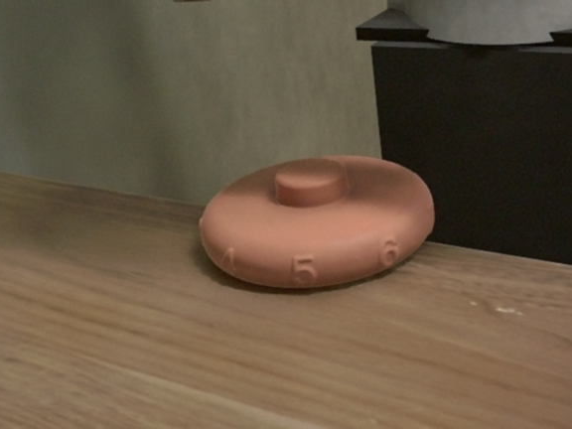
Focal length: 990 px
what is distance of the spot at pixel [70, 211] to the camera
(Unit: cm)
42.3
How far back from the lens is the spot at pixel [152, 166], in cm?
110.7
how far behind the spot at pixel [492, 388], depth-wise, is the spot at pixel [198, 168], in cm?
90.4
